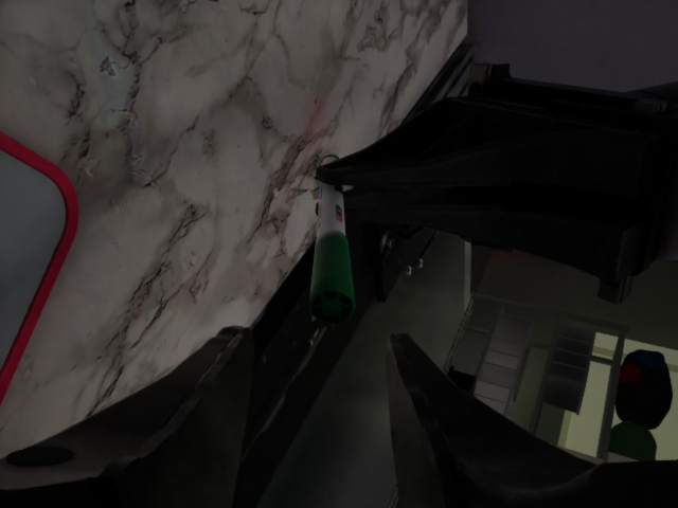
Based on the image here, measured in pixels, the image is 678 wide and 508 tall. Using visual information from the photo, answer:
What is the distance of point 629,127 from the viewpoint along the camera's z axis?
0.209 metres

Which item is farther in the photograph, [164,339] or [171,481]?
[164,339]

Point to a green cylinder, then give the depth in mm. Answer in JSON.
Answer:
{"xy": [331, 293], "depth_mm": 156}

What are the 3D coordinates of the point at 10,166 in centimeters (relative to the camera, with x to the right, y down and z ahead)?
(-12.7, -3.4, 22.6)

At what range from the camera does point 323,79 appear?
1.475 feet

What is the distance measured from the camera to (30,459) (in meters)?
0.072

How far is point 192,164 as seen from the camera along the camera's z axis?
330mm

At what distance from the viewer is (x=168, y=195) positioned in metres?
0.318

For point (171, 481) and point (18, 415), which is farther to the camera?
point (18, 415)

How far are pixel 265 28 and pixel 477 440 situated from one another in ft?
1.108

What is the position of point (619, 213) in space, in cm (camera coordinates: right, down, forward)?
(10.7, -1.6, 22.4)

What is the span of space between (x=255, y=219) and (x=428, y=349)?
0.586 metres

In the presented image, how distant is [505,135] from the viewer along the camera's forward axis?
0.246m

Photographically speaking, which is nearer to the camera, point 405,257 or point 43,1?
point 43,1

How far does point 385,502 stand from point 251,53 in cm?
71.0

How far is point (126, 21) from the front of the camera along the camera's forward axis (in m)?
0.270

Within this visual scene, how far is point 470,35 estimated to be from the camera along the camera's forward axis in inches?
32.69

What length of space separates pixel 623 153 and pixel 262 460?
37.7 centimetres
